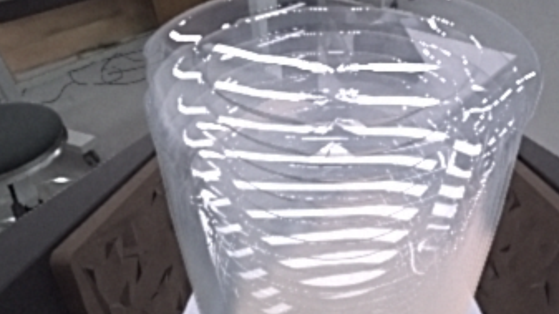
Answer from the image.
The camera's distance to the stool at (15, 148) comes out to 928 millimetres.
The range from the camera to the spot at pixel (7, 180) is 918 millimetres.
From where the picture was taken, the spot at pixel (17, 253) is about 36 millimetres away.
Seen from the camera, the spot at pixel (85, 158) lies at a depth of 1531 millimetres.
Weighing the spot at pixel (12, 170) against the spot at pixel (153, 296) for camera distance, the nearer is the spot at pixel (153, 296).
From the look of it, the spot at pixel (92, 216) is 44 millimetres from the camera.
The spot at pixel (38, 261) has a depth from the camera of 36 millimetres.
